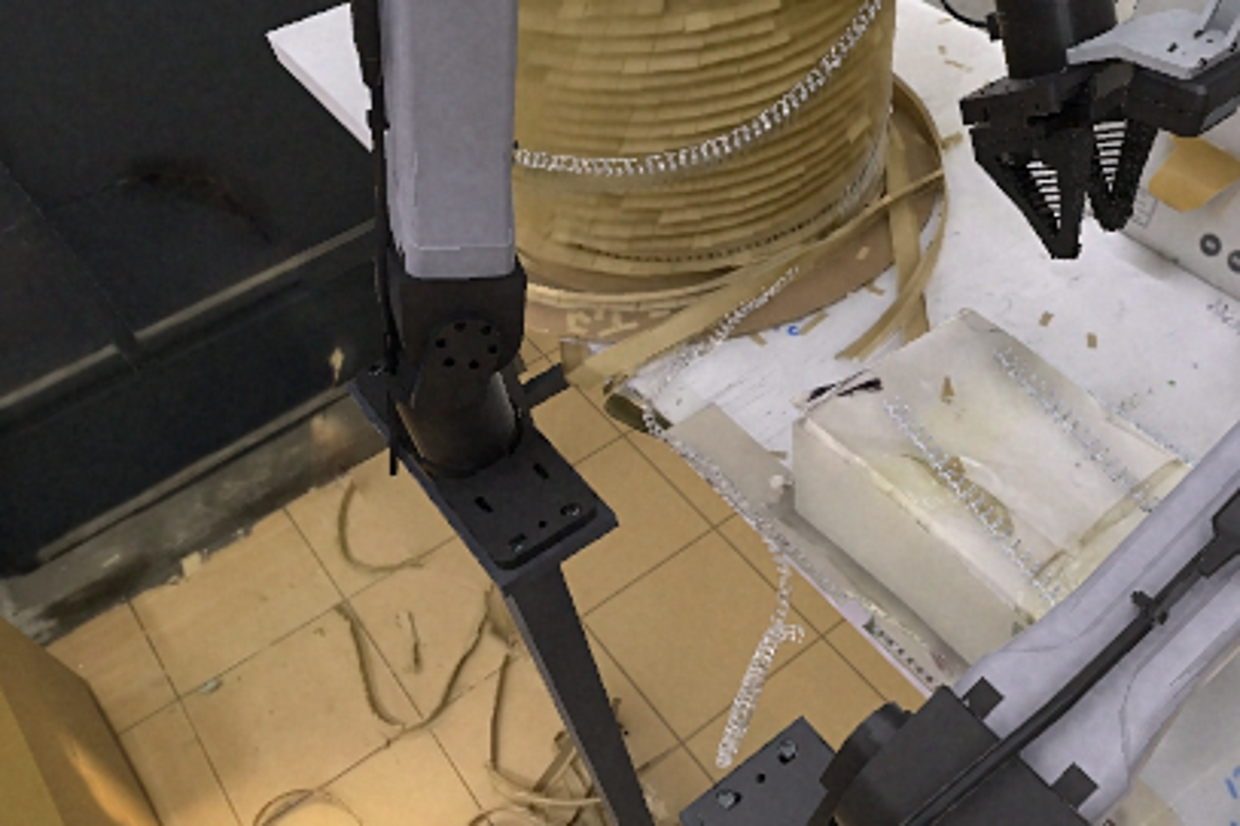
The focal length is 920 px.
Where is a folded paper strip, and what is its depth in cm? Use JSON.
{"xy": [869, 342], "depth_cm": 75.9}
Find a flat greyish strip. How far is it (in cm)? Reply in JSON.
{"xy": [802, 534], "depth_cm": 65.2}
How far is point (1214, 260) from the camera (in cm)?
77.4
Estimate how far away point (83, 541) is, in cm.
170.0
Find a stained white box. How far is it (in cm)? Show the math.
Position in the image: (924, 565)
Edge pixels: (874, 577), (1049, 362)
Size in the image = √((1049 − 874)² + (577 − 362)²) = 277 px
Real size ≈ 18.0 cm
Depth = focal length × real size ÷ size in the image = 920 × 18.0 ÷ 277 = 59.8 cm
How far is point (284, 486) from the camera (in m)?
1.80
